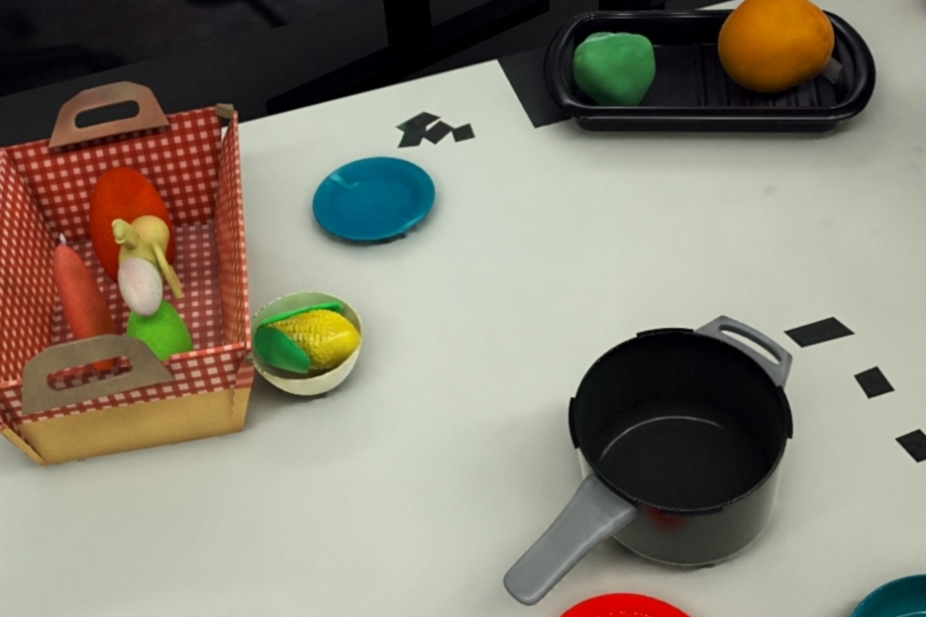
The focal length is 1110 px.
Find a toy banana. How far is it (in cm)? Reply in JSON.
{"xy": [146, 300], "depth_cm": 70.4}
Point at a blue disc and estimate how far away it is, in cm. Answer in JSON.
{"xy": [384, 201], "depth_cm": 89.3}
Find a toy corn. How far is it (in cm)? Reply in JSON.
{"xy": [331, 344], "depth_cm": 73.7}
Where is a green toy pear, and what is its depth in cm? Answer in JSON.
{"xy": [611, 72], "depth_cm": 90.0}
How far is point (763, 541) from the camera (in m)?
0.639
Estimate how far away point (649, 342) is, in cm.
64.8
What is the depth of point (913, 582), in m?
0.585
